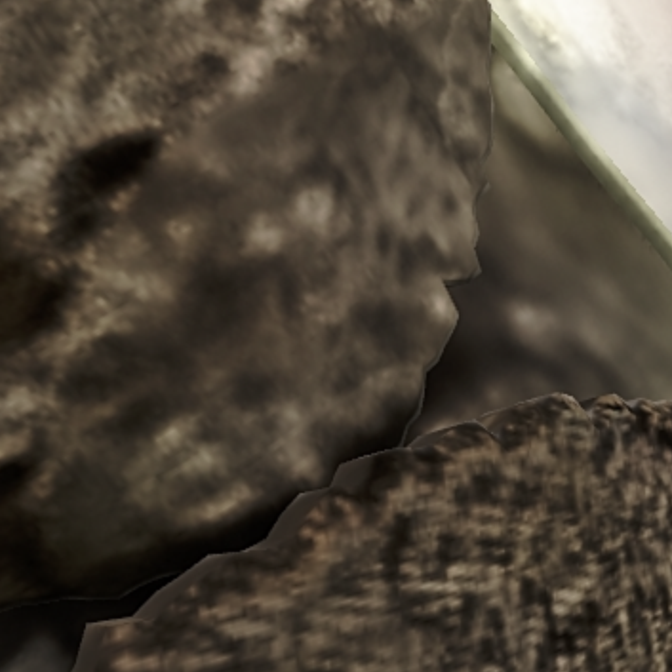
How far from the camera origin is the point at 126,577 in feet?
0.397

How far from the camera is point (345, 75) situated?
15.6 centimetres

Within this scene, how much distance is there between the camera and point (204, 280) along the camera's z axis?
0.448ft

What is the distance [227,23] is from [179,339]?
0.182 ft

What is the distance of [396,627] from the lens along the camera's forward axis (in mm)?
86

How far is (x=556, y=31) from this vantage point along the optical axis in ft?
0.869

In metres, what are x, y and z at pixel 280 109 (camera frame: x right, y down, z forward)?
(-0.009, -0.038, 0.149)

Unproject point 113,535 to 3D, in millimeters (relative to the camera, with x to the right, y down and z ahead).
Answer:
(-34, 31, 122)

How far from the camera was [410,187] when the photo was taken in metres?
0.157

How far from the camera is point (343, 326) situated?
5.73 inches

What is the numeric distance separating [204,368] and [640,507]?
72mm

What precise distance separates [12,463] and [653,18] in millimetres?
263

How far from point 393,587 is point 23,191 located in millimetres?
83

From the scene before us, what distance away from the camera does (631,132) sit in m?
0.265

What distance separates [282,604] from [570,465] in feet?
0.159

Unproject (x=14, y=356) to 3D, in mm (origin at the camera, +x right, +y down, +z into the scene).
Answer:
(-47, 4, 121)

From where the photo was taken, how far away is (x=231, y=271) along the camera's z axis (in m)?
0.139
